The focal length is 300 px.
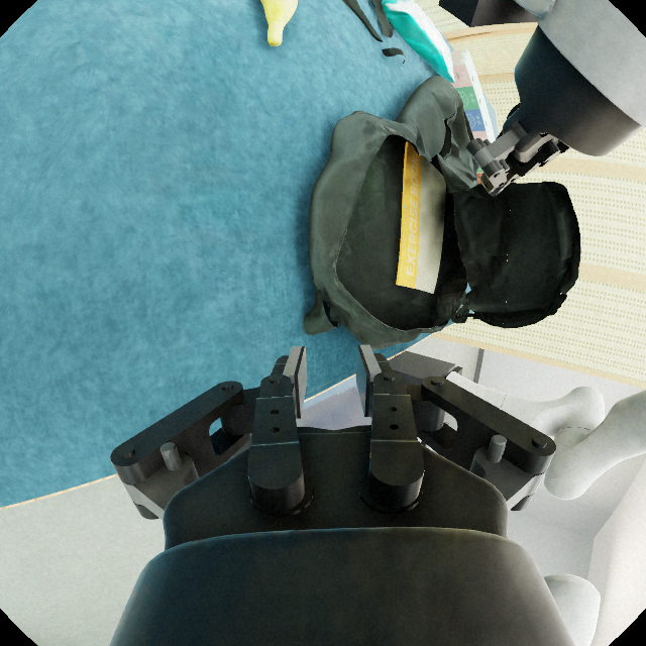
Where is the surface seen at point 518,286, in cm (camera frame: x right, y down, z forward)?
(21.7, -4.1, 27.9)

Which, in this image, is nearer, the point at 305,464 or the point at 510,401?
the point at 305,464

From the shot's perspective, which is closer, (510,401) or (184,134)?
(184,134)

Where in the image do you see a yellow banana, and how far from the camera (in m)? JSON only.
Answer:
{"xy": [275, 19], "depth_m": 0.164}

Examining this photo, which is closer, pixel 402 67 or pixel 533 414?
pixel 402 67

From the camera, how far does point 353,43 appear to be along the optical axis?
25.5 cm

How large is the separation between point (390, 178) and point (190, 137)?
10.01 inches

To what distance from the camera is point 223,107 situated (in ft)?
0.596

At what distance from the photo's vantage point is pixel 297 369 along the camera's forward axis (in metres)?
0.126

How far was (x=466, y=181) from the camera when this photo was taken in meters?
0.372

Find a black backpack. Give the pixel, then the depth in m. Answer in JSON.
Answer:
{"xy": [365, 190], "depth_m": 0.312}

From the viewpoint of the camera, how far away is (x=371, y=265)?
1.125 ft

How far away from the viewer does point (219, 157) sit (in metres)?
0.193

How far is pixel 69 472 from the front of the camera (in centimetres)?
14.3

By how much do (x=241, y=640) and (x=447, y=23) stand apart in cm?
127.6

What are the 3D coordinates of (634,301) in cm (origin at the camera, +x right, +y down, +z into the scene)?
(130.3, -9.1, 74.8)

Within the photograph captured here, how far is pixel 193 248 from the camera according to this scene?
197 millimetres

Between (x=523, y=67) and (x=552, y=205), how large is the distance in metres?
0.121

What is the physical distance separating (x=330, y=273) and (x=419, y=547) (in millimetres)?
247
